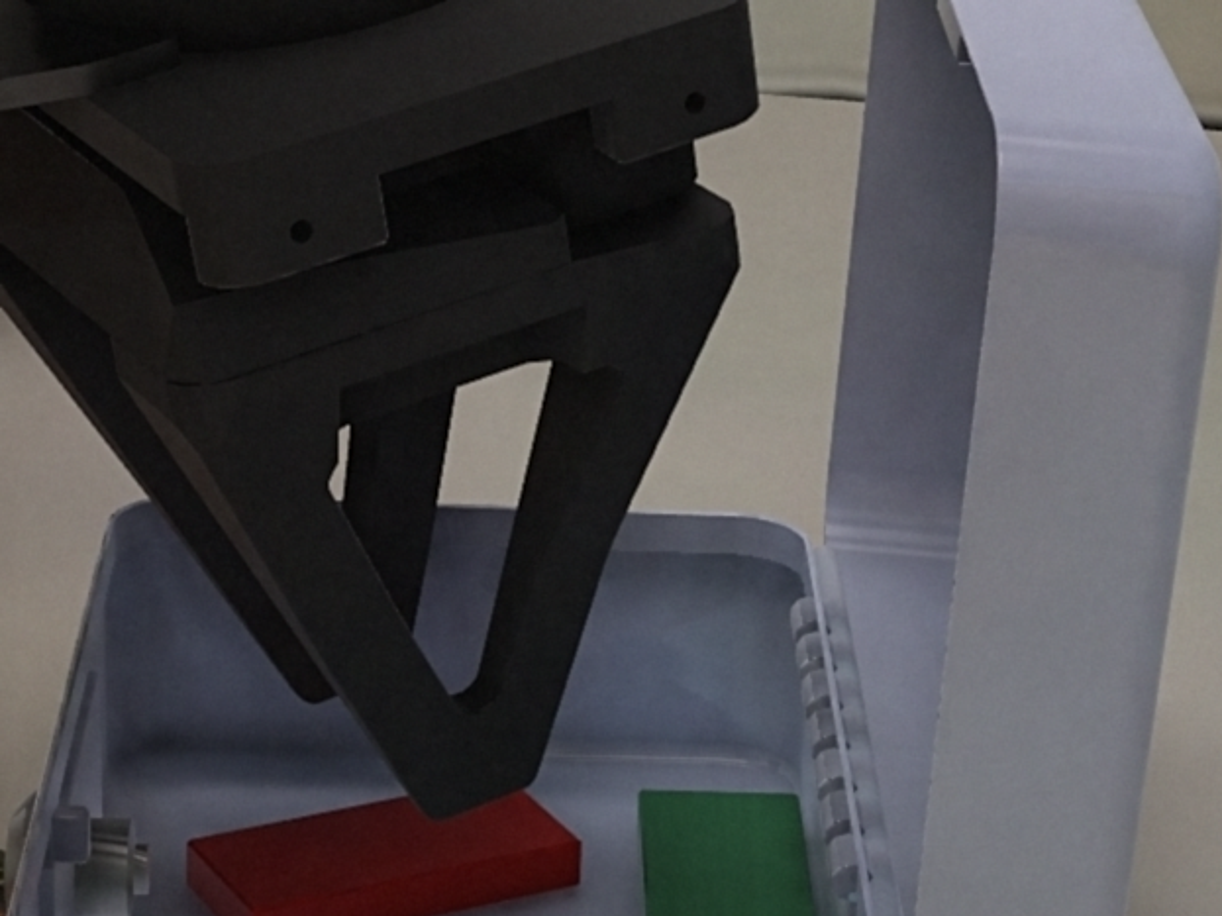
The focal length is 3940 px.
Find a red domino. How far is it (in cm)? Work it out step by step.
Position in the image: (248, 879)
Opposite edges: (202, 902), (566, 828)
Size in pixels = √((566 − 202)² + (902 − 828)²) = 371 px
True size ≈ 4.6 cm
Depth = focal length × true size / size in pixels = 3940 × 4.6 / 371 = 48.9 cm
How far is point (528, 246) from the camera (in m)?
0.415
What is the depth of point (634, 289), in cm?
42.4
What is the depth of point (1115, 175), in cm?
36.7
